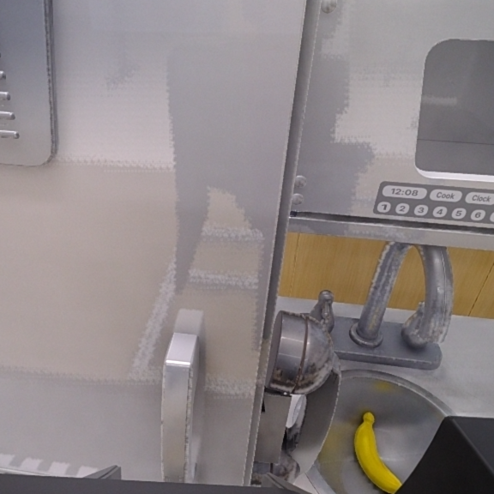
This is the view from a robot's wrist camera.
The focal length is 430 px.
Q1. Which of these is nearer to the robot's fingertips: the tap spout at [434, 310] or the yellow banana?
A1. The tap spout is the closer one.

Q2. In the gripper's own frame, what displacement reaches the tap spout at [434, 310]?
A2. The gripper should go 16.6 cm to the right, 2.7 cm down and 16.4 cm forward.

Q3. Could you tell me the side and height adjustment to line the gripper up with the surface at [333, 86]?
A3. 6.9 cm to the right and 12.4 cm up.

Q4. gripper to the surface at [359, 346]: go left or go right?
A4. Easy: right.

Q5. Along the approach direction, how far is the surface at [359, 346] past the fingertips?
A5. Roughly 27.2 cm.

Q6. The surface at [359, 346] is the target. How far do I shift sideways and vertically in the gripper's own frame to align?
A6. The alignment correction needed for the surface at [359, 346] in the tool frame is 16.0 cm to the right and 13.2 cm down.

